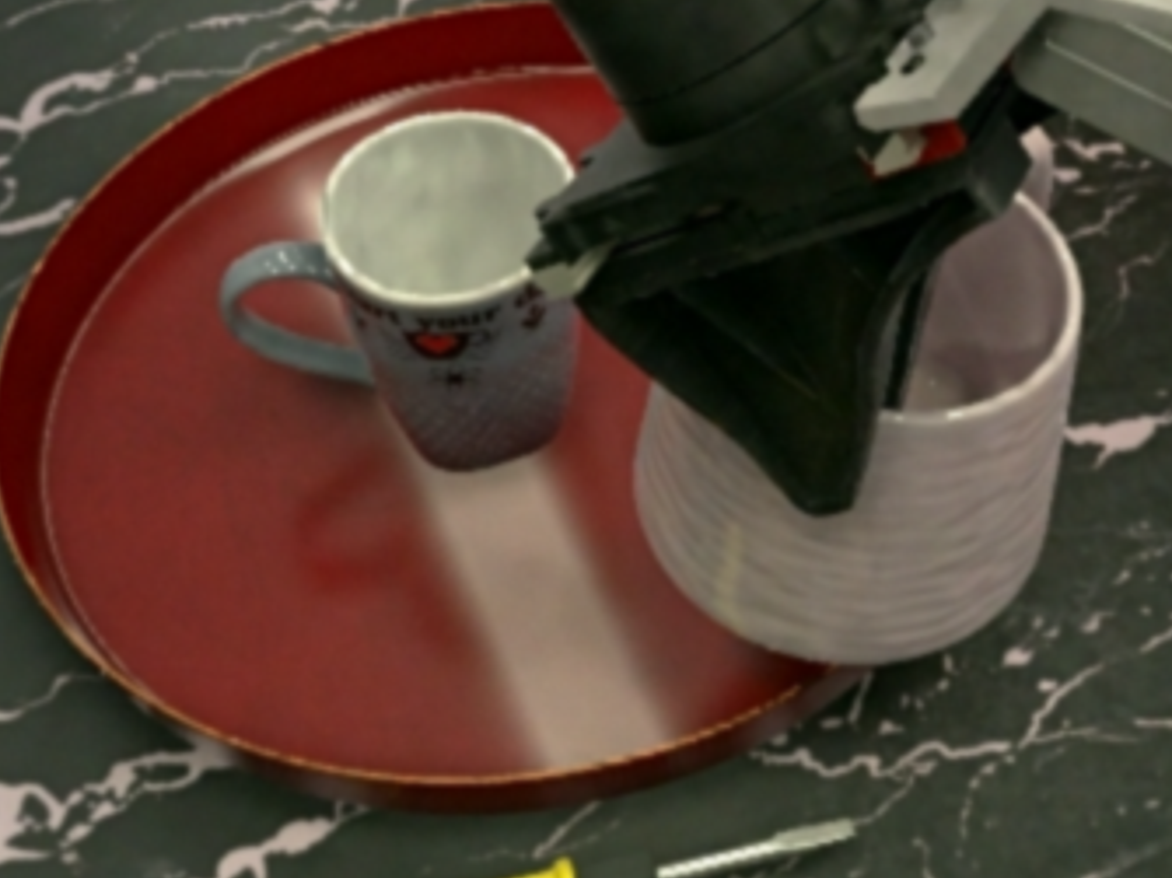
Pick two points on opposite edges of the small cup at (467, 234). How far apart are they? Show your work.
Actual size ≈ 8.5 cm
Opposite edges: (370, 387), (535, 130)
Size in the image = √((535 - 370)² + (387 - 130)²) = 305 px
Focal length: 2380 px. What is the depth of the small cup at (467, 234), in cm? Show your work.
Depth = focal length × actual size / size in the image = 2380 × 8.5 / 305 = 66.3 cm
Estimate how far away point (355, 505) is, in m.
0.680
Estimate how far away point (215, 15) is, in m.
0.836
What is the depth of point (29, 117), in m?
0.797
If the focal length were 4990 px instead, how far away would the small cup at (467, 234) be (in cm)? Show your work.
Depth = focal length × actual size / size in the image = 4990 × 8.5 / 305 = 139.1 cm
